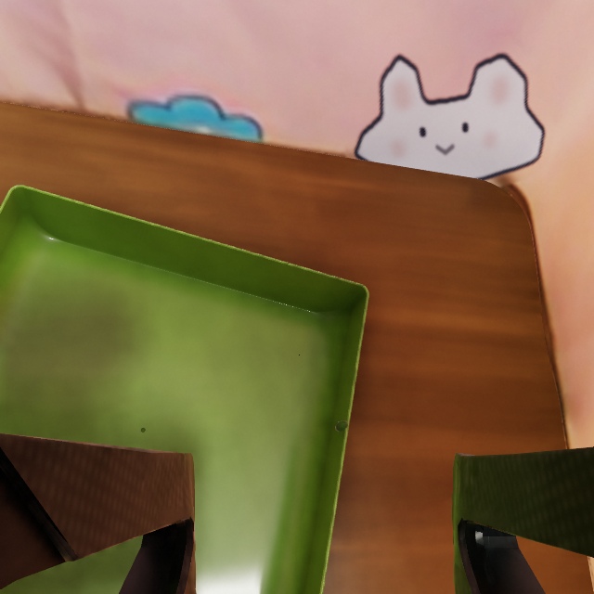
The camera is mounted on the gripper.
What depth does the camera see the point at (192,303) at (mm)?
It's 329mm away.

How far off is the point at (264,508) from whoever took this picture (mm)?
I'd estimate 296mm.

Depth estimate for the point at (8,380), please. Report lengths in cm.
The depth is 29.1cm.

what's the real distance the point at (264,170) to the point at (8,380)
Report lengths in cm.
The distance is about 19.8cm.

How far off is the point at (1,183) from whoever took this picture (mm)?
About 332mm from the camera.

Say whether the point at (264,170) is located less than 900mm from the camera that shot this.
yes

